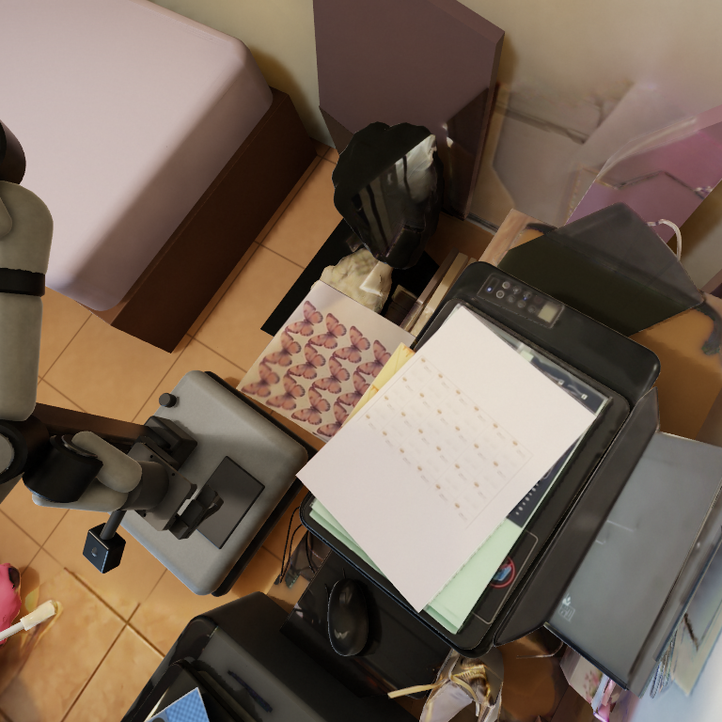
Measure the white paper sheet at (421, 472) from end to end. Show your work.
True size ~ 29.3 cm
Endpoints: (357, 543), (525, 360)
Apparent size = sqrt((525 - 357)**2 + (543 - 360)**2) = 248 px
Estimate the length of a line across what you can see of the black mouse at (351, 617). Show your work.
True size ~ 4.9 cm
Endpoints: (328, 617), (367, 617)
Apparent size = 367 - 328 = 39 px
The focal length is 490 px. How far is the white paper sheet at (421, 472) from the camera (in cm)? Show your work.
Distance = focal length * true size / apparent size = 490 * 29.3 / 248 = 57.9 cm
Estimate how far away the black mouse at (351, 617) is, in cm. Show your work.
Distance = focal length * true size / apparent size = 490 * 4.9 / 39 = 61.6 cm
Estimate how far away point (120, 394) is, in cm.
169.2
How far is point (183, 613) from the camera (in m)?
1.463
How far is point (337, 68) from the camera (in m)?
1.324
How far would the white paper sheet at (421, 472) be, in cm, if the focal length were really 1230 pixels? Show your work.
Distance = focal length * true size / apparent size = 1230 * 29.3 / 248 = 145.3 cm
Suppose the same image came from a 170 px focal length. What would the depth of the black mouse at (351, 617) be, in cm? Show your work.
Distance = focal length * true size / apparent size = 170 * 4.9 / 39 = 21.4 cm
